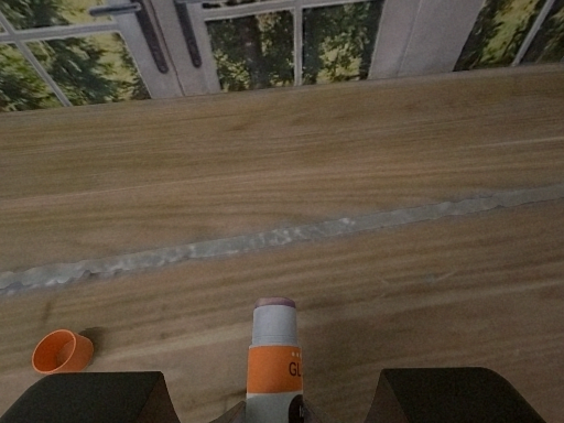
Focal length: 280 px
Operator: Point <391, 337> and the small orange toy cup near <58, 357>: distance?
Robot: 258 millimeters
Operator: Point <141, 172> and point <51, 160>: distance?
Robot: 116 millimeters
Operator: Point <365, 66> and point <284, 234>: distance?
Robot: 323 millimeters
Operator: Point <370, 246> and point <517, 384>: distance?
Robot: 144 millimeters
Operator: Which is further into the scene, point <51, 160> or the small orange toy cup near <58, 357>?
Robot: point <51, 160>
